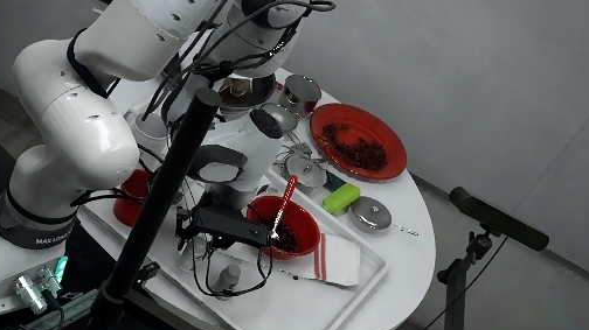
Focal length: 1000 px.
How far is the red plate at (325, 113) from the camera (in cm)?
245.3
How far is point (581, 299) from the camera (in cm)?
280.3
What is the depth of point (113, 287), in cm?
124.2
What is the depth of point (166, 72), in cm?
223.4
